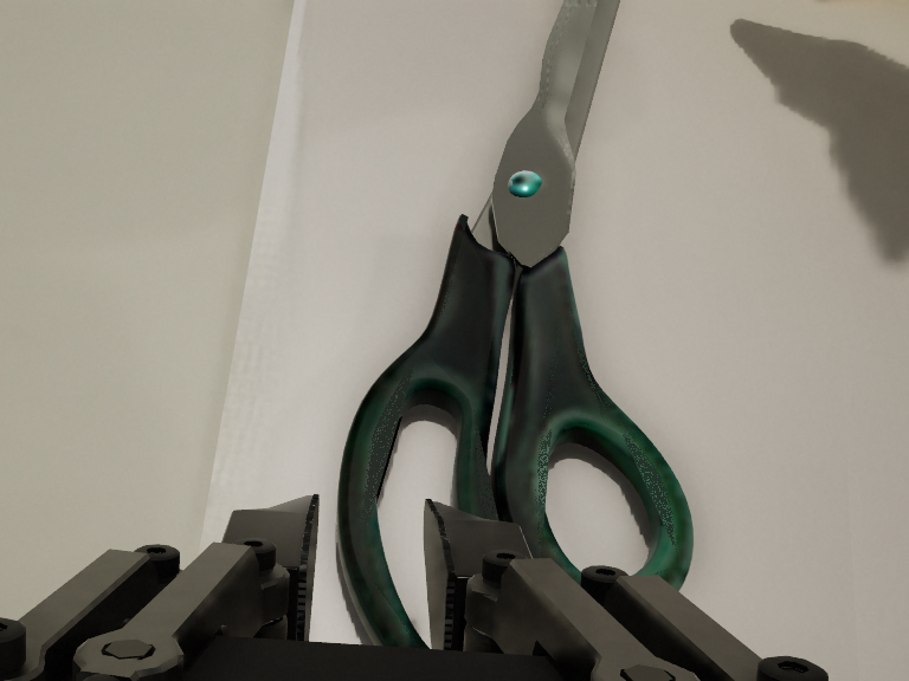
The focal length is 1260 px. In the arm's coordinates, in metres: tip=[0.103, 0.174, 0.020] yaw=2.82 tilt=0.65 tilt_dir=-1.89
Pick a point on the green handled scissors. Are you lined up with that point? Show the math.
Green handled scissors: pixel (508, 224)
Going straight down, the gripper lands at: (367, 550)
Error right in the image ≈ 0.031 m
Error up in the image ≈ 0.083 m
Image right, in the arm's axes = (cos(yaw), sin(yaw)) = (cos(2.82), sin(2.82)) = (-0.949, 0.316)
Image up, in the arm's axes = (-sin(yaw), cos(yaw)) = (-0.316, -0.949)
Move = error right × image right + error up × image up = 0.031 × (-0.949, 0.316) + 0.083 × (-0.316, -0.949) = (-0.056, -0.069) m
Goal = tip + move = (0.103, 0.174) + (-0.056, -0.069) = (0.047, 0.105) m
Length of the move = √((-0.056)² + (-0.069)²) = 0.089 m
Lined up (within 0.02 m)? 0.089 ≥ 0.02, so no
